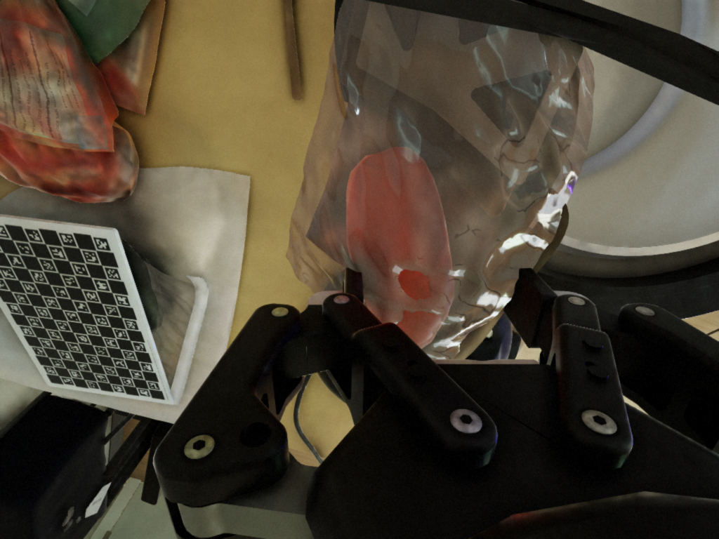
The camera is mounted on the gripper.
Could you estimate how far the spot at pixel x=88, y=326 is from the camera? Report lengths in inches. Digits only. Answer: 20.0
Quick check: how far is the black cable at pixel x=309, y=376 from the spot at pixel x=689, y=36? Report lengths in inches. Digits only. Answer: 20.9
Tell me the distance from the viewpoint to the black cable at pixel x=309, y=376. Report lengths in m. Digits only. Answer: 0.553
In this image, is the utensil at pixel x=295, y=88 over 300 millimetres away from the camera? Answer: Yes
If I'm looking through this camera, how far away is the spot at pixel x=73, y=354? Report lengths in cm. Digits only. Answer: 54.5
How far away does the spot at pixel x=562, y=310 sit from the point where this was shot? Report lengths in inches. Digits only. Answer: 4.6
